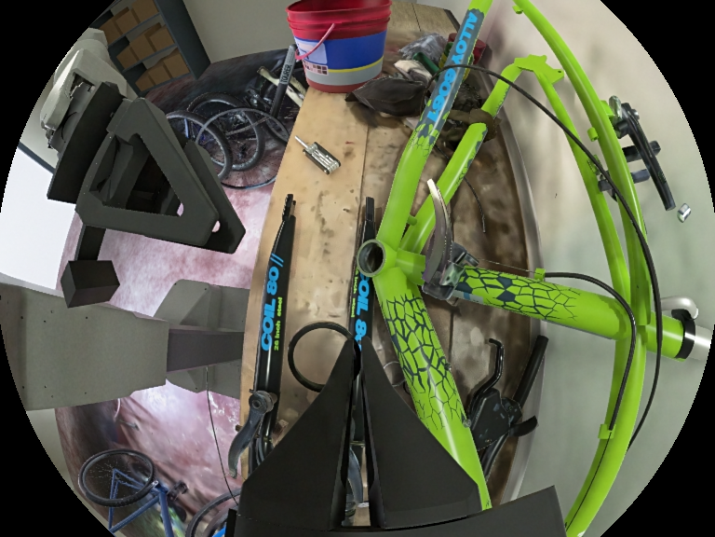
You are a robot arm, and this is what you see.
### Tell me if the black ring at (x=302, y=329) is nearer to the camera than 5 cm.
No.

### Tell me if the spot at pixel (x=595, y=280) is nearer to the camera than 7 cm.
No.

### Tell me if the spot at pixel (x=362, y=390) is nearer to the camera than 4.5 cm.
No.

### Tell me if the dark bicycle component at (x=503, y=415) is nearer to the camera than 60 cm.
Yes.

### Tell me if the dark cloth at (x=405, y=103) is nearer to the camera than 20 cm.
No.

